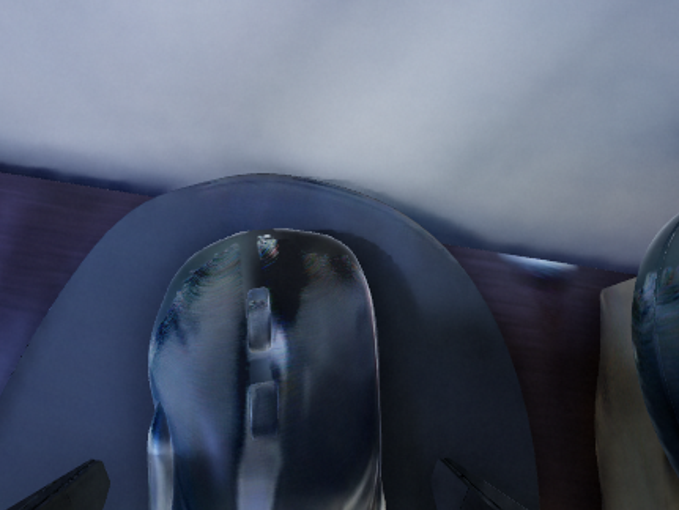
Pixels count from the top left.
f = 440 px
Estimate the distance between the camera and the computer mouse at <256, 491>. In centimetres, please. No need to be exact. That's 11 centimeters.
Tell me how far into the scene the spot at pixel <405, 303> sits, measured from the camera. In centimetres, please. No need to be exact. Somewhere near 16 centimeters.
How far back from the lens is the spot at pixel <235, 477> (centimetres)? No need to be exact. It's roughly 11 centimeters from the lens.
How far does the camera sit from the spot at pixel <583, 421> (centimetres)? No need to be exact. 16 centimeters.
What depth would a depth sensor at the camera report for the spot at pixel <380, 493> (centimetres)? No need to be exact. Its depth is about 12 centimeters.
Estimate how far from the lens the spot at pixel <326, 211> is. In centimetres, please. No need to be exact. 16 centimeters.
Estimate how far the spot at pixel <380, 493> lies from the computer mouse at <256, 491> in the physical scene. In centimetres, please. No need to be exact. About 3 centimeters.
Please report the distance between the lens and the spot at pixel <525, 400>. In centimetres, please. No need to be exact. Roughly 16 centimeters from the viewpoint.
